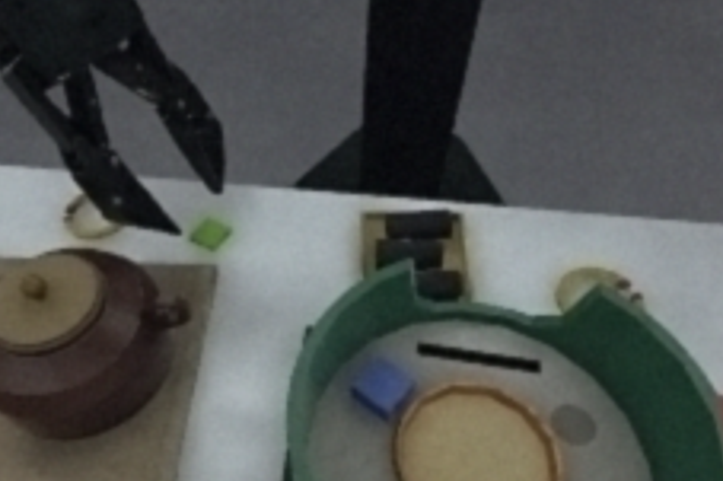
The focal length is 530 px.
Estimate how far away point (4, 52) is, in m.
0.319
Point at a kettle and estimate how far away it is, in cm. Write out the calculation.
Location: (52, 371)
Endpoints: (32, 258), (99, 432)
Span in pixels = sqrt((99 - 32)**2 + (432 - 258)**2) = 186 px
Physical span ~ 10.6 cm
Distance = focal length * physical span / span in pixels = 530 * 10.6 / 186 = 30.2 cm
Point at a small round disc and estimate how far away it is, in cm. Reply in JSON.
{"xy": [469, 469], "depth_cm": 25.4}
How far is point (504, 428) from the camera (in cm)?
26.5
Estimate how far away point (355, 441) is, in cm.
26.8
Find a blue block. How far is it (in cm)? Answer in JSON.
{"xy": [393, 387], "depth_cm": 27.1}
